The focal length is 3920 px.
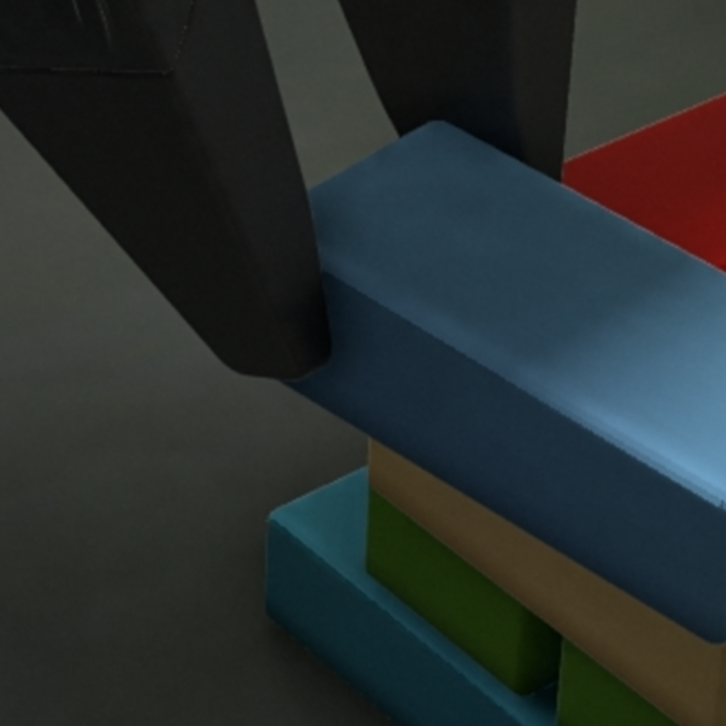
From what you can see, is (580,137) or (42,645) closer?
(42,645)

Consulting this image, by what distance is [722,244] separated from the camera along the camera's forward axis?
0.409 metres

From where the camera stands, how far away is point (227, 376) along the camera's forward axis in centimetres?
49.4

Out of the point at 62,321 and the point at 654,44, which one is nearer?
the point at 62,321

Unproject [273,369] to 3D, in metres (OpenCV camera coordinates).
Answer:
(-0.008, 0.001, 0.340)

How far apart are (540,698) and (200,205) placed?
111mm

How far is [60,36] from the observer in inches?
12.78

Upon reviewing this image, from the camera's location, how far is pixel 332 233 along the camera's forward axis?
340 millimetres

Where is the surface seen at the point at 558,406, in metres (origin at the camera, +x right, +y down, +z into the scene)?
(0.016, 0.004, 0.322)

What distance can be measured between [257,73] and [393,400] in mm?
32

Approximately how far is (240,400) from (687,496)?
18.0 centimetres

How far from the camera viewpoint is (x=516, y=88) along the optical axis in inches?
13.71

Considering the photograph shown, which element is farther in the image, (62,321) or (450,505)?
(62,321)

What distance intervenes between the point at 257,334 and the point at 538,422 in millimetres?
28

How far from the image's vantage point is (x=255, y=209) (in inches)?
12.90

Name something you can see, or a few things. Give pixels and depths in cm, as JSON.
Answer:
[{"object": "light blue block", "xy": [448, 327], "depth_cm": 32.9}]

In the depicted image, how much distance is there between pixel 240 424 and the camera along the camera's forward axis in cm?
48.6

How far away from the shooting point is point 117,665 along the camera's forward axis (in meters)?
0.449
